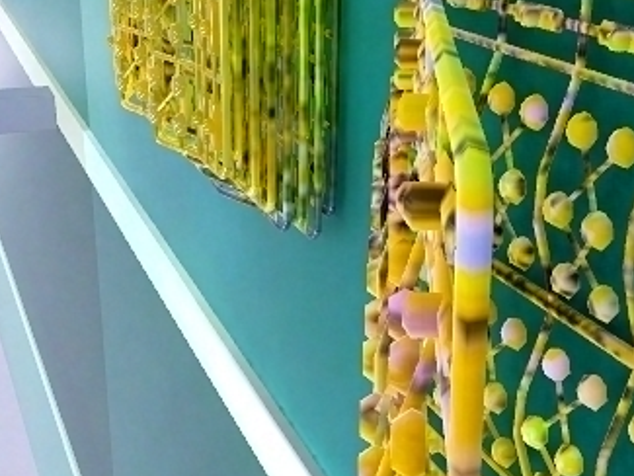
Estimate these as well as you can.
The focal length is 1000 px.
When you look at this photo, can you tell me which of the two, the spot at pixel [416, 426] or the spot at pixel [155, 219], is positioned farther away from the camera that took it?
the spot at pixel [155, 219]
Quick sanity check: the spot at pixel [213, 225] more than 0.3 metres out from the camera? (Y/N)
Y
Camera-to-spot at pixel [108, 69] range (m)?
about 0.824 metres
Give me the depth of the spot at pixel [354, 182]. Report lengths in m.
about 0.400 metres
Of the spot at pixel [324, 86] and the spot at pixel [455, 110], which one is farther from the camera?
the spot at pixel [324, 86]
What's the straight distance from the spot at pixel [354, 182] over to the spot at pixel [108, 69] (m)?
about 0.475 metres
